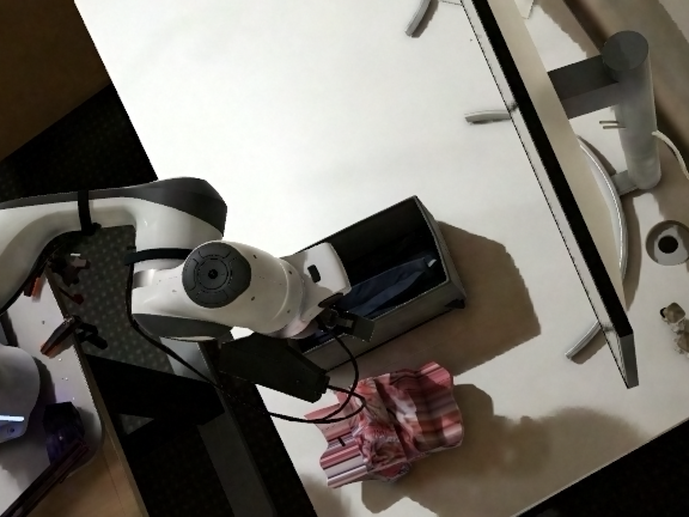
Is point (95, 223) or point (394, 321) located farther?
point (394, 321)

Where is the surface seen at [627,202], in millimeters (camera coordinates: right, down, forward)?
(416, -82, 1431)

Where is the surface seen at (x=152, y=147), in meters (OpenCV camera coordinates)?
(-0.341, -0.196, 1.729)

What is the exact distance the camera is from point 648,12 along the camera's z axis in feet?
3.88

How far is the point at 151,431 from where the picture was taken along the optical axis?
2357 mm

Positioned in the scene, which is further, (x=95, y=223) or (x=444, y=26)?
(x=444, y=26)

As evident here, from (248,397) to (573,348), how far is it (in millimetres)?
1200

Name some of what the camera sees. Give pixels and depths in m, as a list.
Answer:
- monitor (549, 134): 0.938 m

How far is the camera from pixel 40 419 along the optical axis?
5.612 ft

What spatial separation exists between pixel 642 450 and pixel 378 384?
3.150 feet

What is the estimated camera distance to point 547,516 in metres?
2.13

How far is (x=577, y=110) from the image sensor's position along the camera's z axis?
1110 millimetres

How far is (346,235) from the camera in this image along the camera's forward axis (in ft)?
4.74

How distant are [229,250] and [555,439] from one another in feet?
2.07

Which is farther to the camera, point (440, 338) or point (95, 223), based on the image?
point (440, 338)

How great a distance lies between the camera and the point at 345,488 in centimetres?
147.2

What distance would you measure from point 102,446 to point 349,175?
0.63m

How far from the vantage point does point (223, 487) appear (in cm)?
228.9
